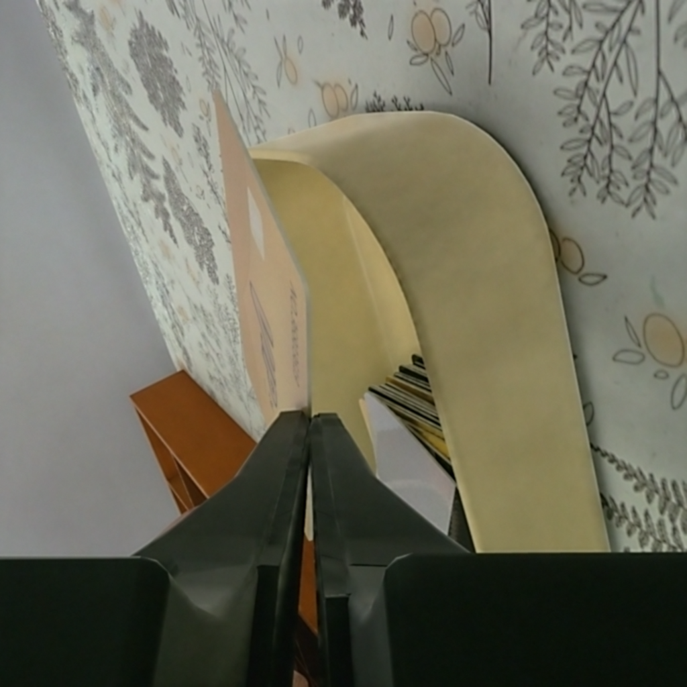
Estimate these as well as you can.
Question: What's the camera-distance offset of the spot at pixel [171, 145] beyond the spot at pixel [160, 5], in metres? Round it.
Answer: 0.07

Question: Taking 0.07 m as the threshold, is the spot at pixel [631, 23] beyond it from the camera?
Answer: yes

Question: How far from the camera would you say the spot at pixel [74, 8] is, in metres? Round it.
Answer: 0.46

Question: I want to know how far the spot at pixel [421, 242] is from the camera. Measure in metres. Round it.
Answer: 0.17

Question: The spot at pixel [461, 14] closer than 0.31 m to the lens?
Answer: yes

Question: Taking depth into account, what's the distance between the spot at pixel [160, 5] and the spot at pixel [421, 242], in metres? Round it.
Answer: 0.24

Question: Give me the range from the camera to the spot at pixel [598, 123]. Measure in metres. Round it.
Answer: 0.16

